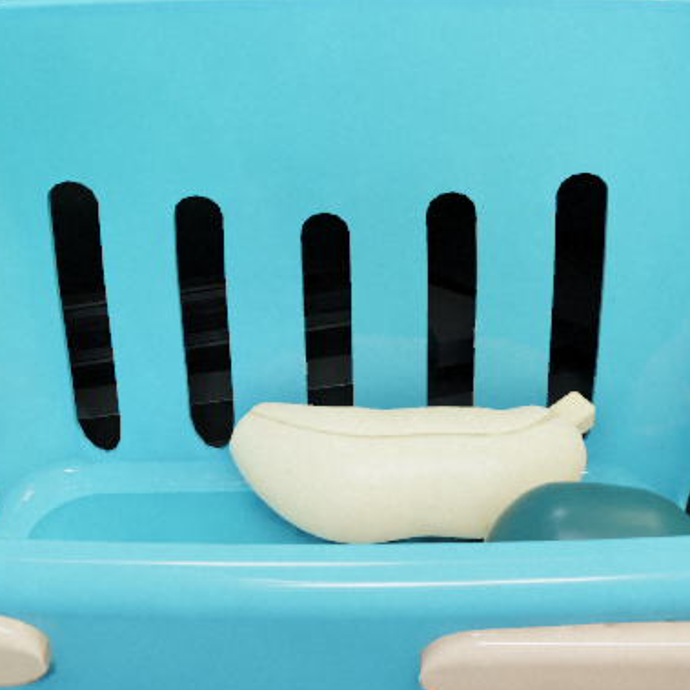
Has point [226, 328] got more than 0.2 m of space between it and the camera? -> yes
Tell me how far into the scene point [66, 408] sits, measured from the camera. -> 0.336 m
Distance of the pale yellow banana at [357, 457] relative to point [226, 328]? -> 0.102 m
